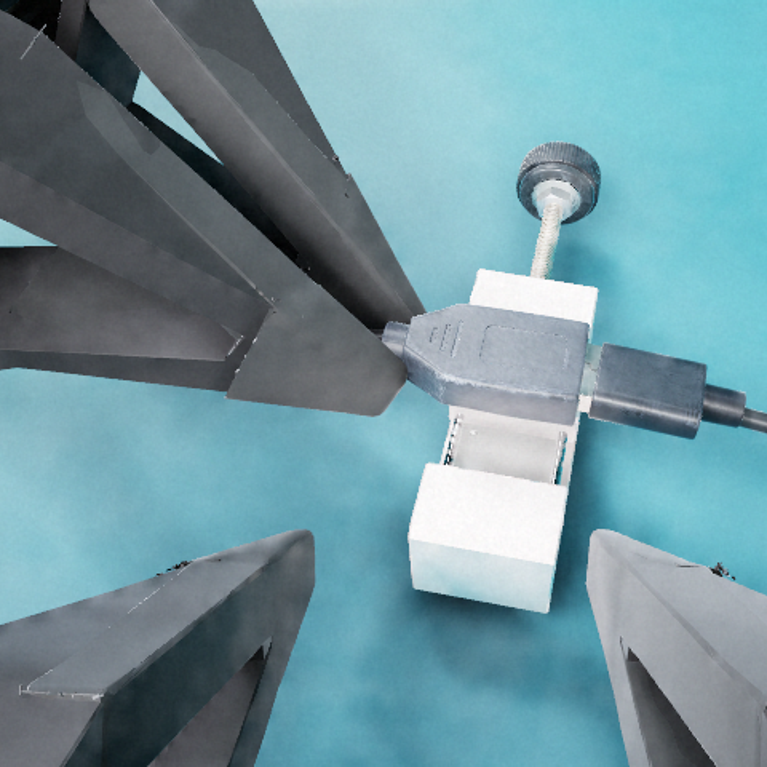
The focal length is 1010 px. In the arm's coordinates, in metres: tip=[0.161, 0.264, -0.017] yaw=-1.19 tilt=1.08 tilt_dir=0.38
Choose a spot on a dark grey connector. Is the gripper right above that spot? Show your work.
Dark grey connector: pixel (449, 350)
Where the gripper would land: (449, 626)
Offset right in the picture ≈ -0.002 m
Offset up in the picture ≈ 0.032 m
Picture right, in the arm's axes = (cos(yaw), sin(yaw)) = (cos(-1.19), sin(-1.19)) = (0.372, -0.928)
Picture up, in the arm's axes = (-sin(yaw), cos(yaw)) = (0.928, 0.372)
Move = offset right · picture right + offset up · picture up = -0.002 · (0.372, -0.928) + 0.032 · (0.928, 0.372) = (0.029, 0.014) m
New position = tip + move = (0.161, 0.264) + (0.029, 0.014) = (0.190, 0.278) m
Length of the move = √(0.029² + 0.014²) = 0.032 m
Lined up (within 0.02 m)? 0.032 ≥ 0.02, so no
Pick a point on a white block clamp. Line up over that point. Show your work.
White block clamp: pixel (520, 483)
Where the gripper would land: (449, 626)
Offset right in the picture ≈ 0.011 m
Offset up in the picture ≈ 0.016 m
Picture right, in the arm's axes = (cos(yaw), sin(yaw)) = (cos(-1.19), sin(-1.19)) = (0.372, -0.928)
Picture up, in the arm's axes = (-sin(yaw), cos(yaw)) = (0.928, 0.372)
Move = offset right · picture right + offset up · picture up = 0.011 · (0.372, -0.928) + 0.016 · (0.928, 0.372) = (0.019, -0.004) m
New position = tip + move = (0.161, 0.264) + (0.019, -0.004) = (0.180, 0.260) m
Length of the move = √(0.019² + (-0.004)²) = 0.019 m
Lined up before moving (within 0.02 m)? 0.019 < 0.02, so yes
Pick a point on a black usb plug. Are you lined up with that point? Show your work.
Black usb plug: pixel (636, 387)
Where the gripper would land: (449, 626)
Offset right in the picture ≈ 0.029 m
Offset up in the picture ≈ 0.026 m
Picture right, in the arm's axes = (cos(yaw), sin(yaw)) = (cos(-1.19), sin(-1.19)) = (0.372, -0.928)
Picture up, in the arm's axes = (-sin(yaw), cos(yaw)) = (0.928, 0.372)
Move = offset right · picture right + offset up · picture up = 0.029 · (0.372, -0.928) + 0.026 · (0.928, 0.372) = (0.035, -0.017) m
New position = tip + move = (0.161, 0.264) + (0.035, -0.017) = (0.196, 0.247) m
Length of the move = √(0.035² + (-0.017)²) = 0.039 m
Lined up (within 0.02 m)? 0.039 ≥ 0.02, so no
